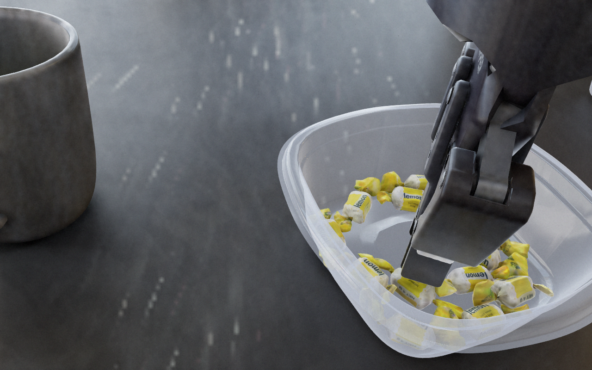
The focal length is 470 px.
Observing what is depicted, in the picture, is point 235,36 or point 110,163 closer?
point 110,163

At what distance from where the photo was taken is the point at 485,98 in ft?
0.515

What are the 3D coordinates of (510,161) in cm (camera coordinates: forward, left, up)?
(15.2, -6.9, 0.8)

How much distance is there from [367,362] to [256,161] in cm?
17.1

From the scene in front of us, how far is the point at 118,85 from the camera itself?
415 millimetres

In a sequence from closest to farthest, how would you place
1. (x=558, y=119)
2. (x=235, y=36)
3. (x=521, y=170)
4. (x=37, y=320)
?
(x=521, y=170)
(x=37, y=320)
(x=558, y=119)
(x=235, y=36)

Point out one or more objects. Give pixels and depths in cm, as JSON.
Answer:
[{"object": "sweet", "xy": [366, 186], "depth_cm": 32.2}, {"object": "yellow candy", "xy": [486, 292], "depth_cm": 25.8}]

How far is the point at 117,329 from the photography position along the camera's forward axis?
0.235 metres

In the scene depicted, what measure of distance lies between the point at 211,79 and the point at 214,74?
1.1 centimetres

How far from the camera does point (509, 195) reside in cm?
14.6

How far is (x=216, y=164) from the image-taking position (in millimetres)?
345

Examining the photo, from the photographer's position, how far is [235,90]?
1.413ft

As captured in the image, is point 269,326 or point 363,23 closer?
point 269,326

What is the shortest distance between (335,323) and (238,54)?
0.325 meters

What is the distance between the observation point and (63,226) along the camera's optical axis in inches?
10.78

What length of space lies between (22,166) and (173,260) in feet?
0.302

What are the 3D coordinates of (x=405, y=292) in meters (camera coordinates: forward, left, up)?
(0.261, -0.060, -0.060)

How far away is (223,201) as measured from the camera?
1.035 ft
